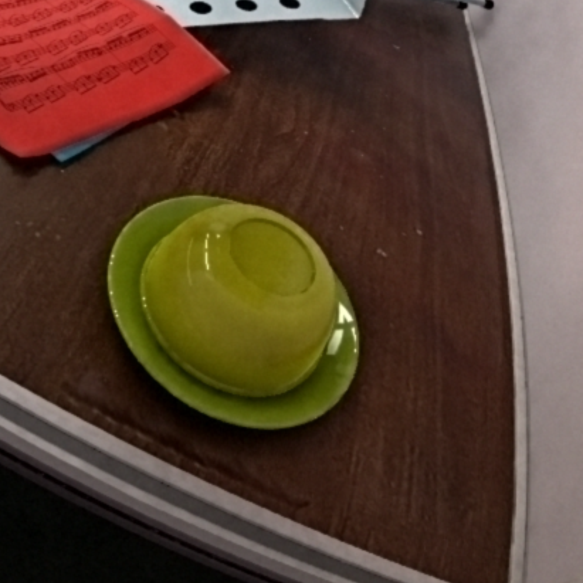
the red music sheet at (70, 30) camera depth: 45.0 cm
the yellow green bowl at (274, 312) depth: 31.7 cm
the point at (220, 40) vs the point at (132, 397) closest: the point at (132, 397)
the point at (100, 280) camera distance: 34.2 cm
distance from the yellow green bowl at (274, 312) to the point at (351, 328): 8.9 cm
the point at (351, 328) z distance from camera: 39.2 cm
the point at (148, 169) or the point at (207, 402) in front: the point at (207, 402)
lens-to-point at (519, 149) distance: 66.4 cm
